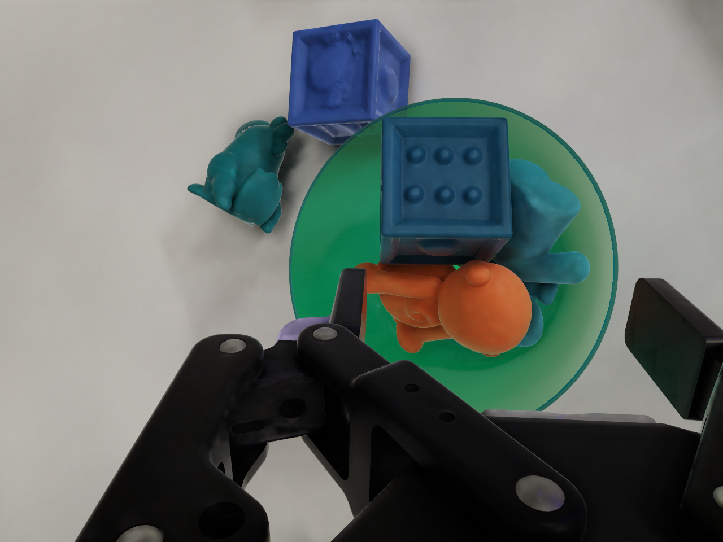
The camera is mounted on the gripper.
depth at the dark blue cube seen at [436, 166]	9 inches.
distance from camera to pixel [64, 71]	19 inches.
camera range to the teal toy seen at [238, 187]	14 inches.
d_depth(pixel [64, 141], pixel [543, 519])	16 inches.
